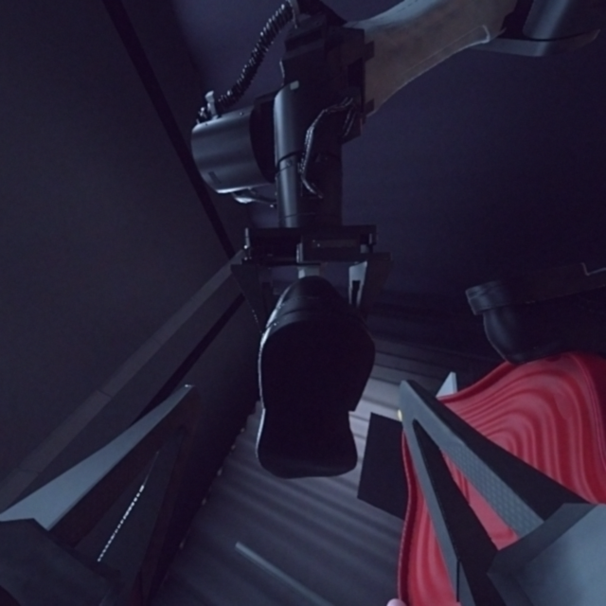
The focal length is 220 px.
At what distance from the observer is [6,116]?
971 millimetres

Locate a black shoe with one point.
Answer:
(294, 368)

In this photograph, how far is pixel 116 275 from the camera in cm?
144.7

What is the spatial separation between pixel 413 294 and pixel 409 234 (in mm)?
499

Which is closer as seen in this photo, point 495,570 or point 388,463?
point 495,570

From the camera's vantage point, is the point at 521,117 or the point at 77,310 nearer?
the point at 521,117

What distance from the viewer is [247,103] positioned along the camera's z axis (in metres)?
1.160

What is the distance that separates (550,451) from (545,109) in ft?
4.180

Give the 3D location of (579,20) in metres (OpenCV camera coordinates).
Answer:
(0.251, -0.256, 0.195)

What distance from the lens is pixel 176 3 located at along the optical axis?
3.217 feet

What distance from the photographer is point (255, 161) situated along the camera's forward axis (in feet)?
0.594

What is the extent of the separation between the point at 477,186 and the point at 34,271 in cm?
230.0

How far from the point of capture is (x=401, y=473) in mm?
1399

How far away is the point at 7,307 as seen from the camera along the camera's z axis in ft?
3.445

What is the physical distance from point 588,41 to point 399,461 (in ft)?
6.043

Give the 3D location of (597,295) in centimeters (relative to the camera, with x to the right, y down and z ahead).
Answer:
(30.2, -0.7, 22.2)

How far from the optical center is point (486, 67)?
81.5 cm

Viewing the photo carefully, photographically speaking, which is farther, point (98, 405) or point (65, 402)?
point (65, 402)
